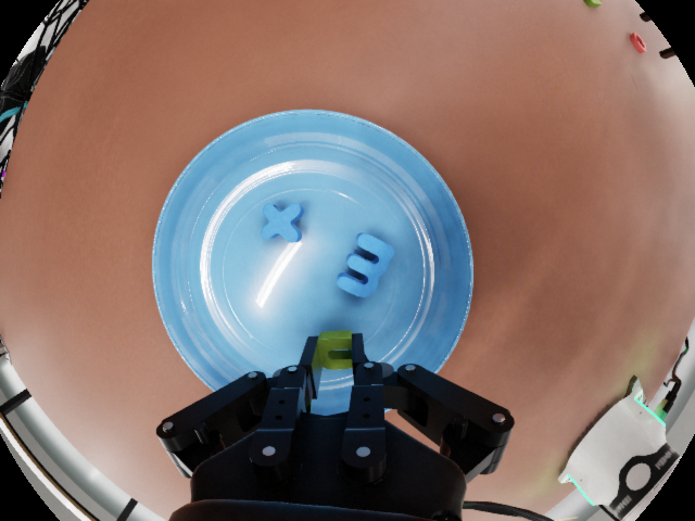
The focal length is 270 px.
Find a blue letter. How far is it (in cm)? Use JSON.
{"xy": [376, 245], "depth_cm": 15.2}
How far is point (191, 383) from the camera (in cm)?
18.9
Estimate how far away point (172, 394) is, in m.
0.192
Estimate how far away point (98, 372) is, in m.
0.193
